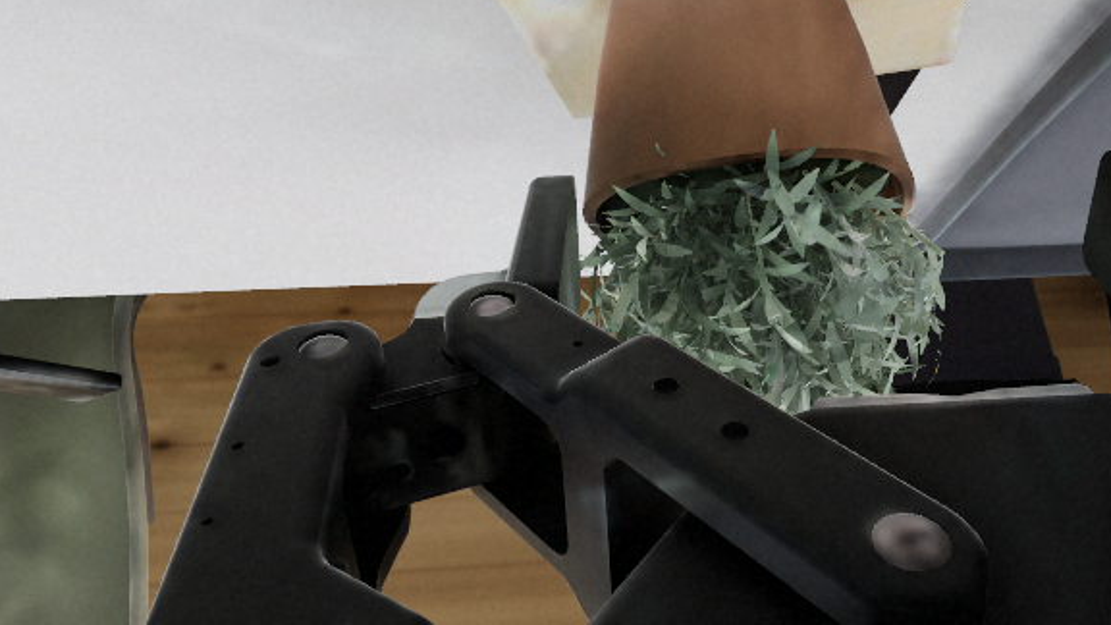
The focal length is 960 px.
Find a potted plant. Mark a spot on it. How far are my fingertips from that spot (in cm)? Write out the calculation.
Where the fingertips would meet: at (818, 179), depth ≈ 17.2 cm
Potted plant: at (774, 85), depth ≈ 22.0 cm
Forward = object depth − fingertip depth = 22.0 − 17.2 = 4.8 cm
Right of the fingertips ≈ -0.2 cm
Down from the fingertips ≈ -2.3 cm
Straight-line distance = √(forward² + right² + down²) = √(4.8² + (-0.2)² + (-2.3)²) = 5.3 cm
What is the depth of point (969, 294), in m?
1.910
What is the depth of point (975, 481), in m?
0.089
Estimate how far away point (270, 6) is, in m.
0.379
